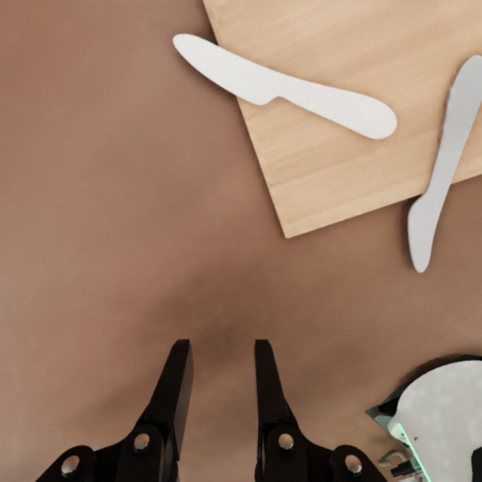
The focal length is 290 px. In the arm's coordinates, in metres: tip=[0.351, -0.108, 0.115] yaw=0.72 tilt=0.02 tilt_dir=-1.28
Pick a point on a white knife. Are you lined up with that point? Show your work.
White knife: pixel (251, 84)
Going straight down, the gripper lands at: (233, 221)
Gap right in the picture: about 0.016 m
Gap up in the picture: about 0.118 m
Picture right, in the arm's axes = (cos(yaw), sin(yaw)) = (cos(0.72), sin(0.72)) = (0.752, 0.659)
Picture up, in the arm's axes = (-sin(yaw), cos(yaw)) = (-0.659, 0.752)
Move = gap right * picture right + gap up * picture up = 0.016 * (0.752, 0.659) + 0.118 * (-0.659, 0.752) = (-0.066, 0.099) m
Goal = tip + move = (0.351, -0.108) + (-0.066, 0.099) = (0.285, -0.009) m
Length of the move = sqrt((-0.066)^2 + 0.099^2) = 0.119 m
Lined up (within 0.02 m)? 0.119 >= 0.02, so no
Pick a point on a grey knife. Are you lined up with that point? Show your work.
Grey knife: pixel (462, 99)
Going straight down, the gripper lands at: (233, 221)
Gap right in the picture: about 0.174 m
Gap up in the picture: about 0.107 m
Picture right, in the arm's axes = (cos(yaw), sin(yaw)) = (cos(0.72), sin(0.72)) = (0.752, 0.659)
Picture up, in the arm's axes = (-sin(yaw), cos(yaw)) = (-0.659, 0.752)
Move = gap right * picture right + gap up * picture up = 0.174 * (0.752, 0.659) + 0.107 * (-0.659, 0.752) = (0.060, 0.195) m
Goal = tip + move = (0.351, -0.108) + (0.060, 0.195) = (0.411, 0.087) m
Length of the move = sqrt(0.060^2 + 0.195^2) = 0.204 m
Lined up (within 0.02 m)? 0.204 >= 0.02, so no
